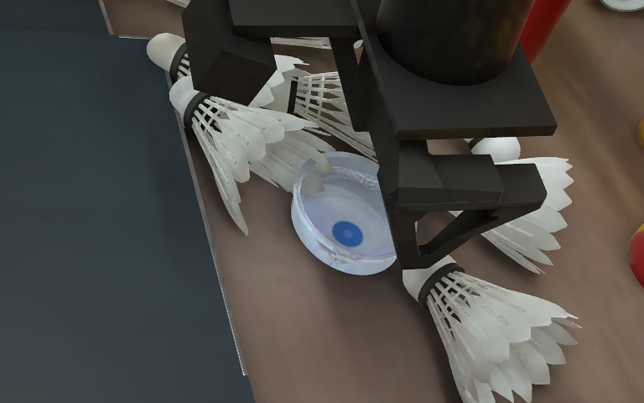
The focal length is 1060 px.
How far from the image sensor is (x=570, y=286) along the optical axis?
0.549 metres

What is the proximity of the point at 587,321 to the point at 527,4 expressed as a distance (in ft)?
0.670

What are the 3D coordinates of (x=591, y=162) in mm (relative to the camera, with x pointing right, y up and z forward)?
(159, 23, 622)

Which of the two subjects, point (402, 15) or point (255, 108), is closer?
point (402, 15)

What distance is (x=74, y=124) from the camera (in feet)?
1.621

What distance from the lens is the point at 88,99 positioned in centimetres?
50.7

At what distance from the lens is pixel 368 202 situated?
0.538 m

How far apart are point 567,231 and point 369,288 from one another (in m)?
0.135

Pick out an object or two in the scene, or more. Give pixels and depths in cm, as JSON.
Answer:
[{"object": "white shuttlecock", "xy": [248, 142], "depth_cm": 48.6}]

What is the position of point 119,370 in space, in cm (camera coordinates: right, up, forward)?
(-8.0, -6.7, 41.8)

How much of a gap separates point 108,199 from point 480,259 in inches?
7.55

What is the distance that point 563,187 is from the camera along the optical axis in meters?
0.517

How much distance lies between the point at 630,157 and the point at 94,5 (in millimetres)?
325

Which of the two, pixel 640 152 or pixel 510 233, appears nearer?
pixel 510 233

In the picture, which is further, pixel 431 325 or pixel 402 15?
pixel 431 325

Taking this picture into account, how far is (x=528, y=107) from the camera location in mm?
412

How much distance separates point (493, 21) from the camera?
0.390 meters

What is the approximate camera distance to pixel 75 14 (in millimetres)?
548
